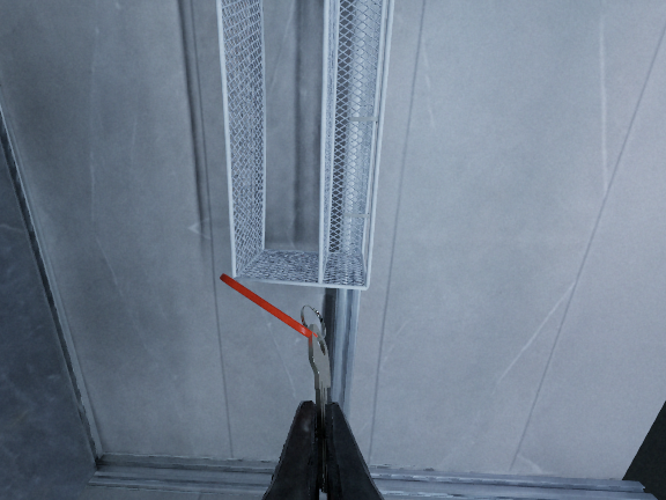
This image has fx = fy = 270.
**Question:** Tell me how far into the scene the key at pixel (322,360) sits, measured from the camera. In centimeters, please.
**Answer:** 11.0 centimeters

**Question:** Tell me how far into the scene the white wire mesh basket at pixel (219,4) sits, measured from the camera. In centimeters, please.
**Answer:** 18.3 centimeters

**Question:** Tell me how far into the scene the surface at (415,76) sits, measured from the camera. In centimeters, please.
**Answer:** 31.9 centimeters

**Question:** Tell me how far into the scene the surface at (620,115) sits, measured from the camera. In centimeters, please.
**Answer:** 35.5 centimeters

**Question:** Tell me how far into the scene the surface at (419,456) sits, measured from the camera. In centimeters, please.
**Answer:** 50.4 centimeters

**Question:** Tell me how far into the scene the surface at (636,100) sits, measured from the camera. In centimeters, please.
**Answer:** 35.2 centimeters

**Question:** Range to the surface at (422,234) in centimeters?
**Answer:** 37.7 centimeters

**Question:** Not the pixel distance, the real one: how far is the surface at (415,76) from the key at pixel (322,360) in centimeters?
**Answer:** 33.4 centimeters

